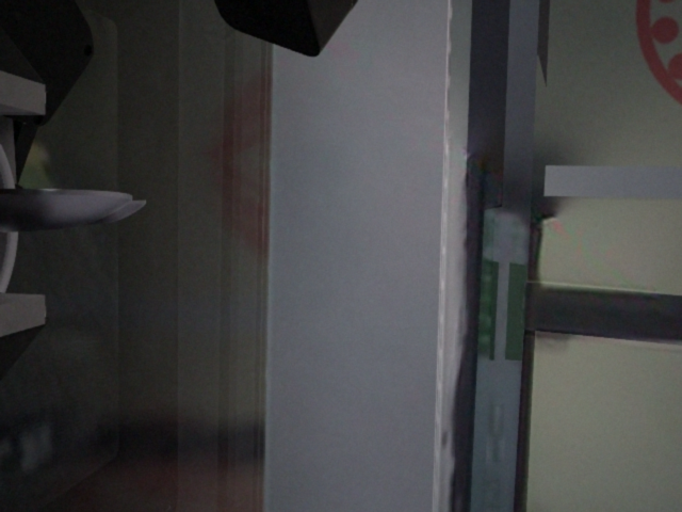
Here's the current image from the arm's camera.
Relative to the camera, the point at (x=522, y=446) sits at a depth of 0.982 m.
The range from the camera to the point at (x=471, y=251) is 0.970 m.
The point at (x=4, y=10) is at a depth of 0.255 m.
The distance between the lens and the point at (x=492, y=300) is 0.975 m.
